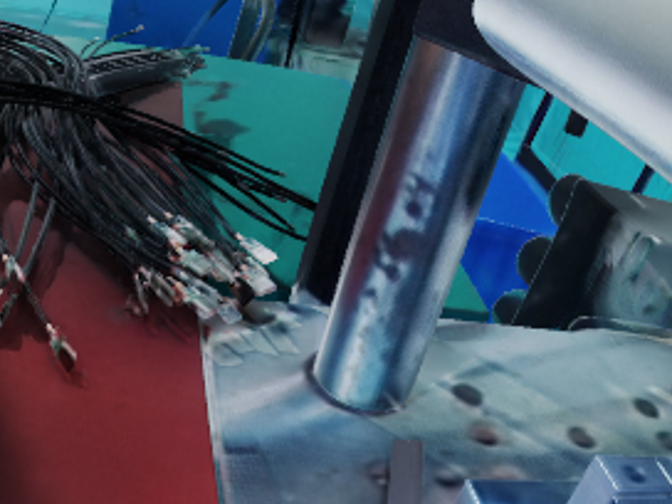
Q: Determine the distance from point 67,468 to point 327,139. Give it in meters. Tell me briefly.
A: Taking depth into account, point 67,468 and point 327,139 are 0.529 m apart.
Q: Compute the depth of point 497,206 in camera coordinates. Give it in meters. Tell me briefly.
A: From the viewpoint of this photo, point 497,206 is 1.835 m away.
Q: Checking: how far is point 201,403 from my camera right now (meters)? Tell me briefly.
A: The distance from the camera to point 201,403 is 0.290 m.
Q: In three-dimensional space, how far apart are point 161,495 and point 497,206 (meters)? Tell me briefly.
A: The segment joining point 161,495 and point 497,206 has a length of 1.658 m.
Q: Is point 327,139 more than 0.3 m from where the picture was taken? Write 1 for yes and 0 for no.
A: 1
